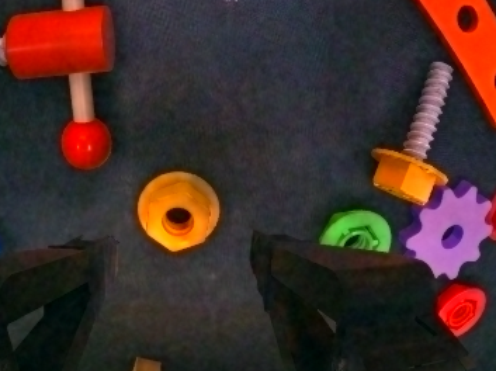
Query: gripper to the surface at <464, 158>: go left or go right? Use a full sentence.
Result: With respect to the fingers, the surface at <464, 158> is located on the right.
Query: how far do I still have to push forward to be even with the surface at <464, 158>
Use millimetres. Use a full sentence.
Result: The approach-axis offset between the TCP and the surface at <464, 158> is 32 millimetres.
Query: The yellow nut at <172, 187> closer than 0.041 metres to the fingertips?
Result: yes
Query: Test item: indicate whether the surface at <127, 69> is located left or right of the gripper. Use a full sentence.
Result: With respect to the fingers, the surface at <127, 69> is located on the left.
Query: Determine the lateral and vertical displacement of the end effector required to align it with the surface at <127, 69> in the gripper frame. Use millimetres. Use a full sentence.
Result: In the gripper frame, pointing the fingers straight at the surface at <127, 69> calls for a shift of 23 millimetres to the left and 59 millimetres up.
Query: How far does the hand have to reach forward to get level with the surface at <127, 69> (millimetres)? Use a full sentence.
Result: The remaining forward travel before the fingers are even with the surface at <127, 69> is 28 millimetres.
